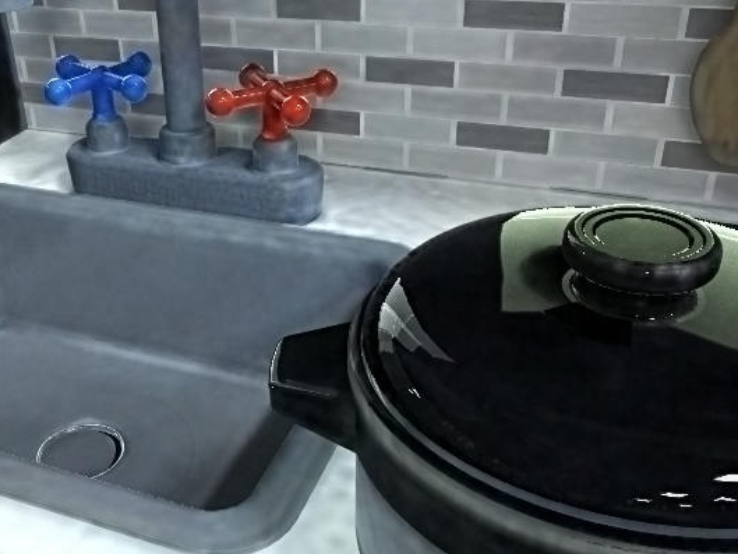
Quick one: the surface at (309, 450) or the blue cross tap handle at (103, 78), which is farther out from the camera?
the blue cross tap handle at (103, 78)
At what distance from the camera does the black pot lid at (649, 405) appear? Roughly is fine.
0.17 m
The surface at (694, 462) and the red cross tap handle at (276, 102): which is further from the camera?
the red cross tap handle at (276, 102)
